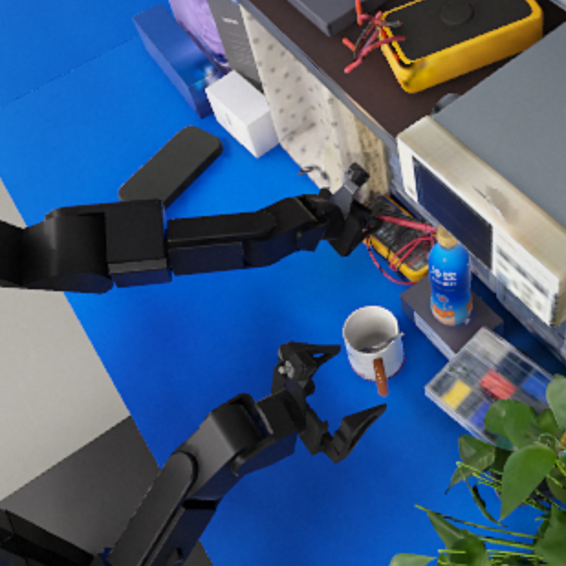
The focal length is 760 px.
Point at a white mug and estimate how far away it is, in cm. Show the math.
Position in the image: (378, 367)
Edges: (364, 307), (386, 395)
Size in the image = √((386 − 364)² + (395 − 307)²) = 91 px
Real size ≈ 13.4 cm
Distance from the camera = focal length × real size ÷ size in the image = 760 × 13.4 ÷ 91 = 111.9 cm
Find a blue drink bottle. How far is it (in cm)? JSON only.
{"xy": [458, 306], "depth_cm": 109.4}
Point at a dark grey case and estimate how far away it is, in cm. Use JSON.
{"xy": [200, 154], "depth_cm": 143.0}
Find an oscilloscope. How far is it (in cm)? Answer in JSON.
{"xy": [559, 226], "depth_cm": 62.0}
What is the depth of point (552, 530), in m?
0.831
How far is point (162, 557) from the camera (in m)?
0.842
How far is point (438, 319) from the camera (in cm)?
113.2
